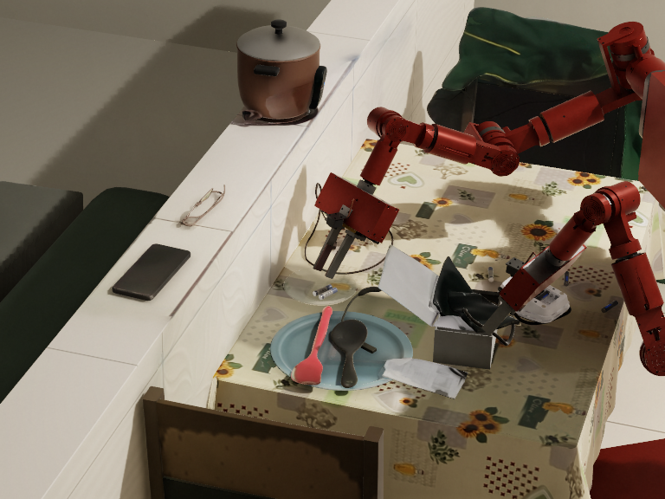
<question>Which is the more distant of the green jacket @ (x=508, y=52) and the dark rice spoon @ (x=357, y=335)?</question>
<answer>The green jacket.</answer>
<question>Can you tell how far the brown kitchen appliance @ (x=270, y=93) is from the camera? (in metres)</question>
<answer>Approx. 3.57 m.</answer>
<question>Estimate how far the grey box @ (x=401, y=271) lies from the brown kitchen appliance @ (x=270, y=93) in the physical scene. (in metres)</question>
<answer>Approx. 0.48 m.</answer>
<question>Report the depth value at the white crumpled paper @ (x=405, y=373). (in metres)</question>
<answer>Approx. 3.26 m.</answer>
